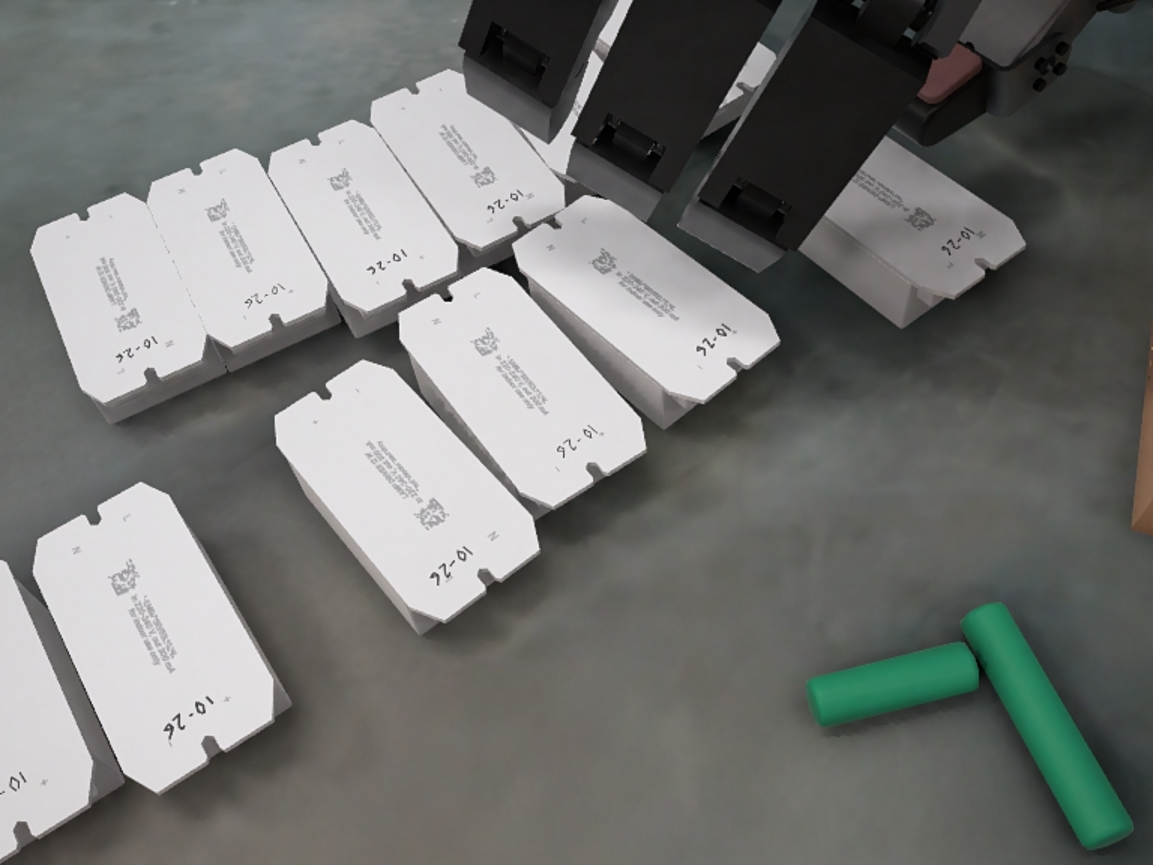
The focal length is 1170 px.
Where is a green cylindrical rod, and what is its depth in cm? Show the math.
Pixel: (1014, 673)
Opposite edges: (980, 606), (1112, 843)
Apparent size = √((1112 - 980)² + (843 - 606)²) = 271 px
True size ≈ 6.0 cm
Depth = focal length · true size / apparent size = 1170 · 6.0 / 271 = 25.9 cm
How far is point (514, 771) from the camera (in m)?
0.288
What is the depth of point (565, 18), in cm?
26.6
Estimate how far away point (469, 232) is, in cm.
36.4
